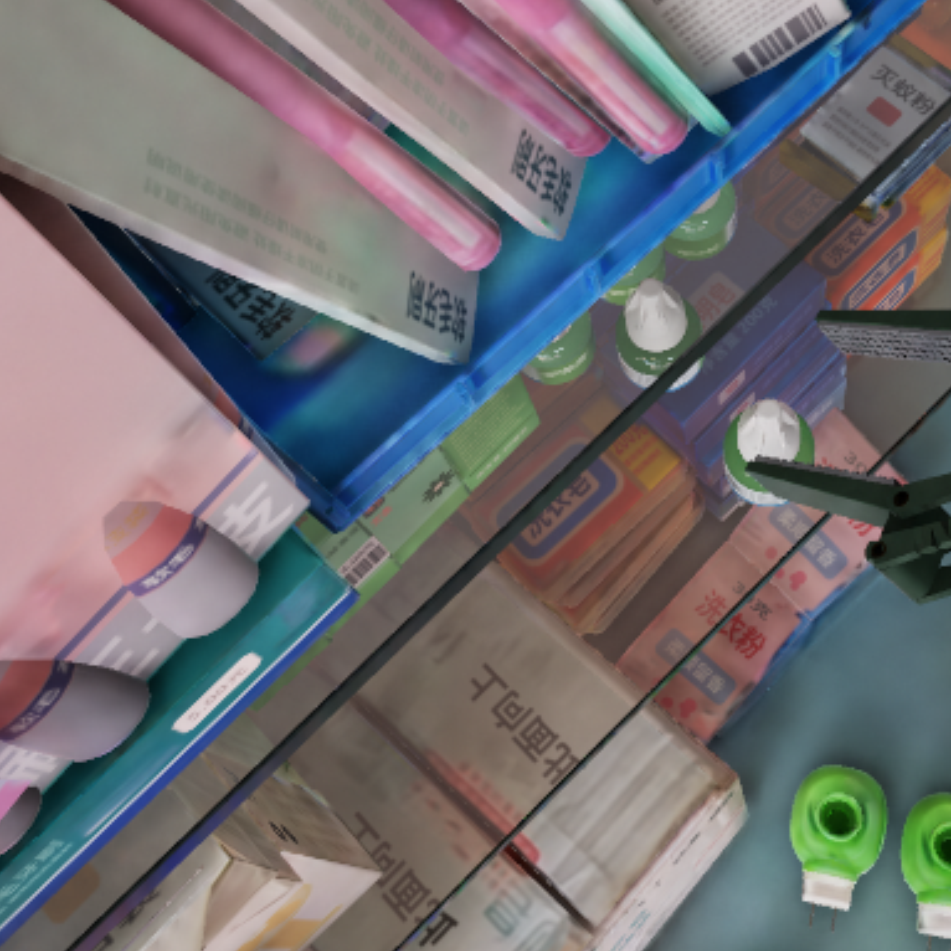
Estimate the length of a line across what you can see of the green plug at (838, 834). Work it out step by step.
True size ≈ 7.9 cm
Edges: (838, 764), (838, 908)
Size in the image = 908 - 764 = 144 px
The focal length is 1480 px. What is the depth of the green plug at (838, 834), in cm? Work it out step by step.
Distance from the camera = focal length * true size / size in the image = 1480 * 7.9 / 144 = 81.2 cm
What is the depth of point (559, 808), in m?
0.73
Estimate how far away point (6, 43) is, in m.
0.22
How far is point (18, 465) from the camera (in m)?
0.25
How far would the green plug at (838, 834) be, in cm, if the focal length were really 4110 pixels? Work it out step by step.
Distance from the camera = focal length * true size / size in the image = 4110 * 7.9 / 144 = 225.5 cm
